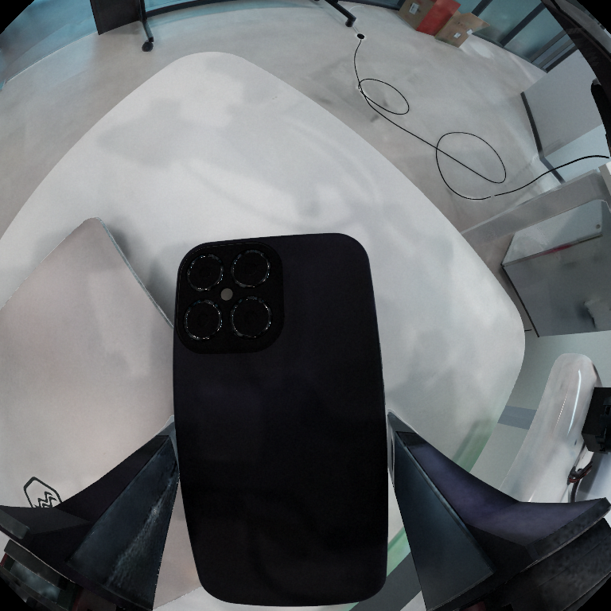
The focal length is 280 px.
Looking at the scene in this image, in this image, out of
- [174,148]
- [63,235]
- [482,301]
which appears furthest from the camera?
[482,301]

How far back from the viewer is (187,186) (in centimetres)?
16.9

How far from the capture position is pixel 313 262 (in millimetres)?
109

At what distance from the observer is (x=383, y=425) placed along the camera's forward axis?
9.3 centimetres

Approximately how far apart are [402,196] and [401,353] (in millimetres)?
127

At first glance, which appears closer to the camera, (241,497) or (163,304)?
(241,497)

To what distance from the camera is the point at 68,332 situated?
119 mm

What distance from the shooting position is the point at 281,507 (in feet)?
0.276

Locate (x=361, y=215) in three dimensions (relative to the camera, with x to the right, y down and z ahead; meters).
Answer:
(0.042, -0.067, 0.199)

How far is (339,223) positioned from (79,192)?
0.642ft

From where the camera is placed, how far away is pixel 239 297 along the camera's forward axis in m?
0.103

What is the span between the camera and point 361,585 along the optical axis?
2.86 inches

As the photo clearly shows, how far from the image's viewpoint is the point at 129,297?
132mm

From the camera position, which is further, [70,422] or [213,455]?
[70,422]

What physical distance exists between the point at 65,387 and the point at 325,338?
0.148m

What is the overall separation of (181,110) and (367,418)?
24.5 cm

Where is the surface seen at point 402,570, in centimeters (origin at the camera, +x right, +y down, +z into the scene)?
(14.2, 38.5, 26.3)
